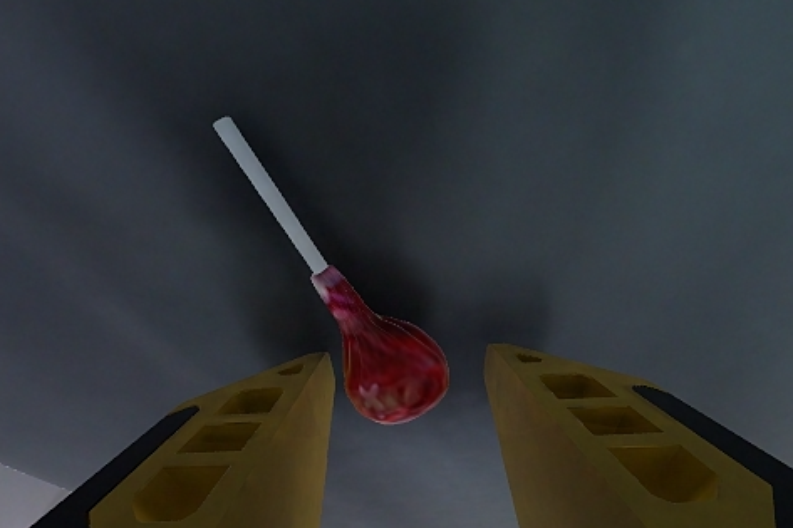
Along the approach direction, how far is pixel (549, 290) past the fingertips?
0.6 cm.
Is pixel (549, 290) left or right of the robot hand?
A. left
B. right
B
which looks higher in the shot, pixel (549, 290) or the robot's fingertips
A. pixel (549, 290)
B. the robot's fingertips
A
